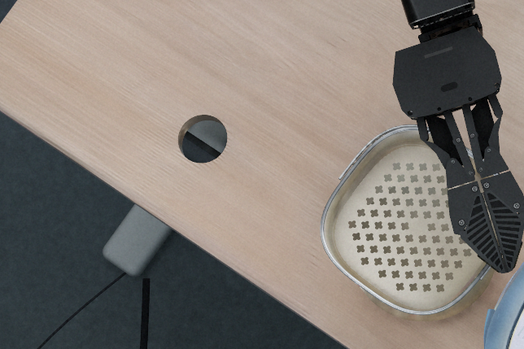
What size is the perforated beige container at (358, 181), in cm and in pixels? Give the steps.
Actual size ~ 14.6 cm
Edge pixels: (358, 157), (436, 313)
Apparent size = sqrt((436 - 358)**2 + (313 - 157)**2) = 174 px
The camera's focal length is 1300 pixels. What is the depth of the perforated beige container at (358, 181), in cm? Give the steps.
Distance = focal length * actual size / apparent size = 1300 * 14.6 / 174 = 109.1 cm
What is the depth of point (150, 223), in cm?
189.6
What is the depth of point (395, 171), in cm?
110.6
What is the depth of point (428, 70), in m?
0.98
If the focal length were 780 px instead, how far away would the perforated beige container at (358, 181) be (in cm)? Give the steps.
Distance = focal length * actual size / apparent size = 780 * 14.6 / 174 = 65.4 cm
